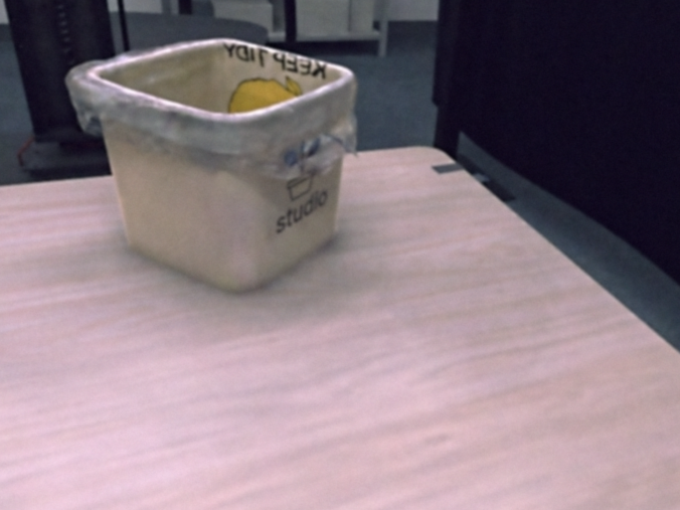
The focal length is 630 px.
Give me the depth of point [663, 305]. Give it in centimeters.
146.1
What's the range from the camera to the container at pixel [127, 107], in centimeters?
43.5
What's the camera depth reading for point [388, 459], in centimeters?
36.7
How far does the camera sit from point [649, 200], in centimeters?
133.9
